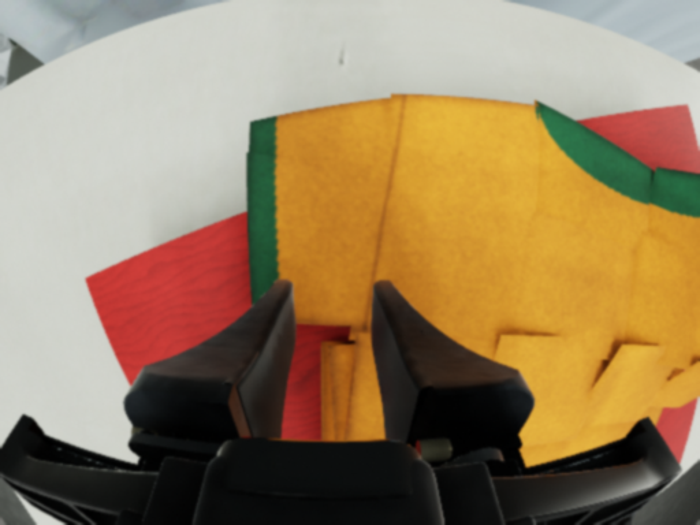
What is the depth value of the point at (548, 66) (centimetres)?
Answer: It's 23.8 centimetres away.
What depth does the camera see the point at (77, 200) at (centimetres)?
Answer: 21.6 centimetres or so.
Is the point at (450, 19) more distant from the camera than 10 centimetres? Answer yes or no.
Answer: yes
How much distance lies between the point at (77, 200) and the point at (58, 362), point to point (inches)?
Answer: About 6.1 inches.
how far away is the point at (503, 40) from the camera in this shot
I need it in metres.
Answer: Estimated at 0.231 metres.
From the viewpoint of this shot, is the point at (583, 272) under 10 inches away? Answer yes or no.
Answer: yes
